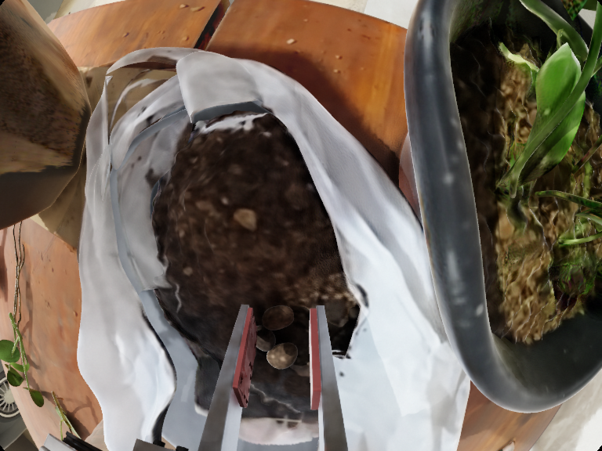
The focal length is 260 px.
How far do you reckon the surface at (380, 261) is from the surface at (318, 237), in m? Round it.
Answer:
0.03
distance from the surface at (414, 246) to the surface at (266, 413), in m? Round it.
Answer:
0.15
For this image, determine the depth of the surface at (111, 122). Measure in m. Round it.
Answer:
0.14
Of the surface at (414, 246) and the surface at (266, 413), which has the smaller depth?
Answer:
surface at (414, 246)
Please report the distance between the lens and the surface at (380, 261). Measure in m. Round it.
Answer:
0.11
